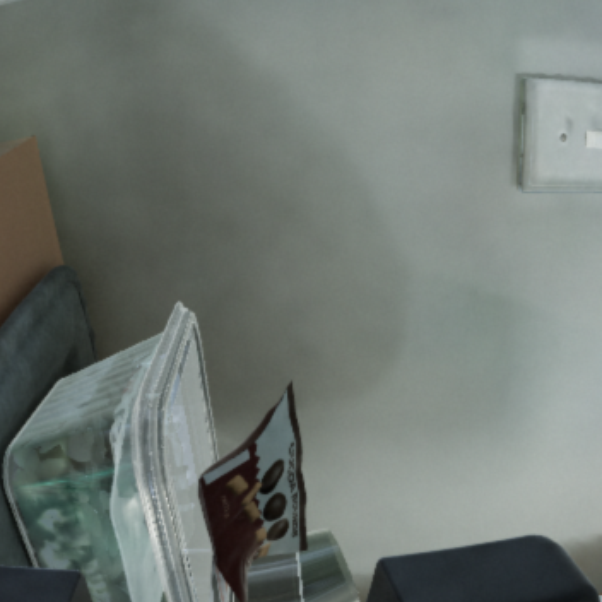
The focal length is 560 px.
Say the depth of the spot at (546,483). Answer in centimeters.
Approx. 48 cm
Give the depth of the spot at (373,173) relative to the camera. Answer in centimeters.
Approx. 33 cm
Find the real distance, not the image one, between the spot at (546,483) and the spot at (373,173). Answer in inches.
Approx. 13 in
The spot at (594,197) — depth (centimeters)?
Approx. 35 cm
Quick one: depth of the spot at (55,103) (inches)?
Approx. 11 in
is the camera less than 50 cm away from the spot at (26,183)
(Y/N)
Y
